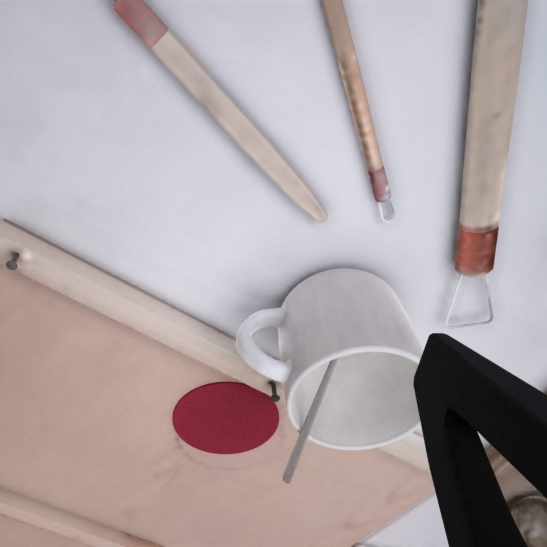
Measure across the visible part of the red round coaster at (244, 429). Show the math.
Physical size ~ 8.9 cm
Edges: (172, 417), (279, 417)
Apparent size = 279 - 172 = 107 px
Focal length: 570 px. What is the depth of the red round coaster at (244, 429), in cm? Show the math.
Distance = focal length * physical size / apparent size = 570 * 8.9 / 107 = 47.4 cm
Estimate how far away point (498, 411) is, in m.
0.09
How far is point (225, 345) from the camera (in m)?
0.42
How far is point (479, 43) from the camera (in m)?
0.30
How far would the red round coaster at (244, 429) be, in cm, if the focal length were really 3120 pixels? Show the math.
Distance = focal length * physical size / apparent size = 3120 * 8.9 / 107 = 259.5 cm
